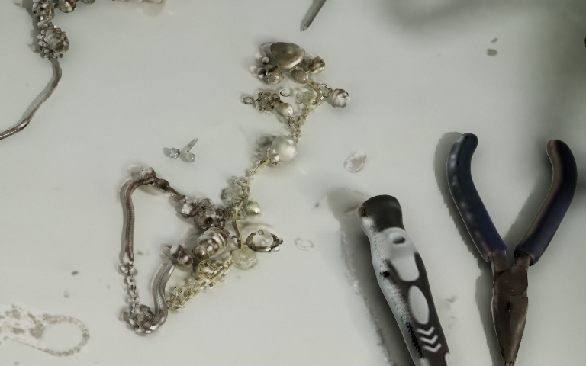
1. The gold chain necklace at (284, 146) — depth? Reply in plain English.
Its depth is about 69 cm.
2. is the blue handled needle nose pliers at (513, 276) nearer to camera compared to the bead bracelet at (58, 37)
yes
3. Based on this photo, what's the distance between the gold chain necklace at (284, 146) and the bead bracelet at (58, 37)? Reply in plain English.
Around 12 cm, point to point.
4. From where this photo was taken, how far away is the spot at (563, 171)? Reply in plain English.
Roughly 68 cm.
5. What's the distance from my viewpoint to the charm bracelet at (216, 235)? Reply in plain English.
About 65 cm from the camera.
